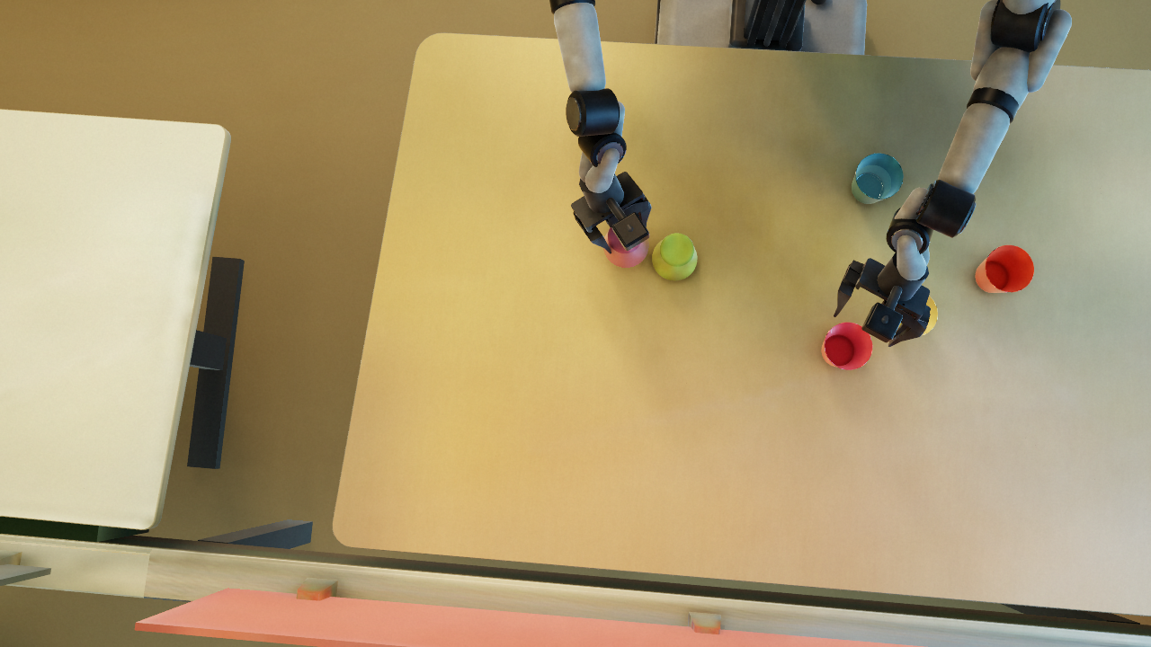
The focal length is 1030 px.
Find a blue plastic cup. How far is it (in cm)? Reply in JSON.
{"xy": [876, 178], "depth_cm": 169.8}
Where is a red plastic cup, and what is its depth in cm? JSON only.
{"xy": [1020, 270], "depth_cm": 166.5}
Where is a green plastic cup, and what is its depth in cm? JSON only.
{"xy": [681, 265], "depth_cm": 165.4}
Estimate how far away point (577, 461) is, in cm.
170.5
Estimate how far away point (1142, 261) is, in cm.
170.0
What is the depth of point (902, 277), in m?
1.457
